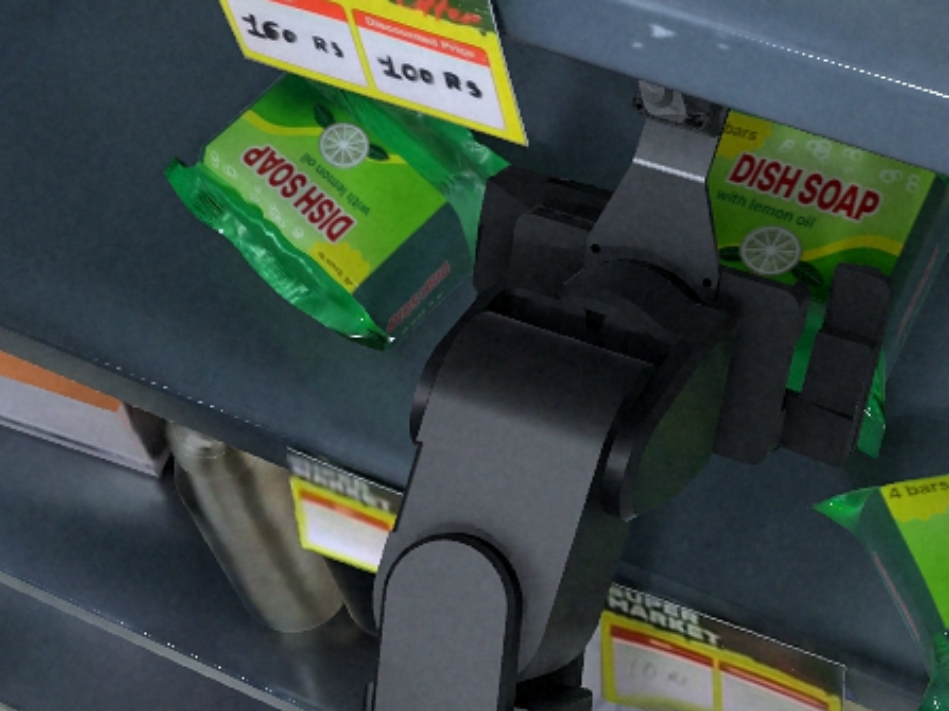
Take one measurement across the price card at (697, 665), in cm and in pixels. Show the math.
Actual size: about 10.2 cm
Edge pixels: (601, 640), (842, 703)
Size in pixels = sqrt((842 - 601)^2 + (703 - 640)^2) = 249 px
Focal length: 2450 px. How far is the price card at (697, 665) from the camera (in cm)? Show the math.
Distance from the camera = focal length * actual size / size in pixels = 2450 * 10.2 / 249 = 100.4 cm
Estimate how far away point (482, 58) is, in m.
0.681
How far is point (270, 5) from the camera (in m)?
0.720
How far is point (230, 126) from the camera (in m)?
1.045
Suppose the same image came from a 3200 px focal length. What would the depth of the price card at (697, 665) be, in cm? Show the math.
Distance from the camera = focal length * actual size / size in pixels = 3200 * 10.2 / 249 = 131.1 cm
